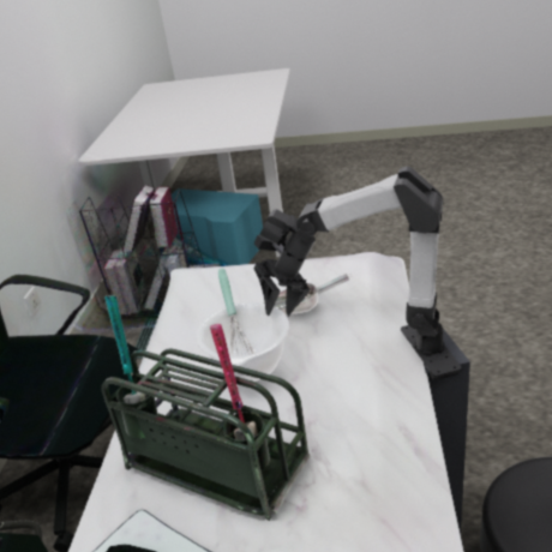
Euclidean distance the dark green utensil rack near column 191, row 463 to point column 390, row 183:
0.69 m.
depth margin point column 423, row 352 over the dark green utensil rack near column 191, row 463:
0.29 m.
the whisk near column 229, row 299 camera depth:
1.57 m.
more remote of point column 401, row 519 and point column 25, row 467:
Point column 25, row 467.
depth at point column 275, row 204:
3.25 m.
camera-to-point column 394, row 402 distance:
1.42 m.
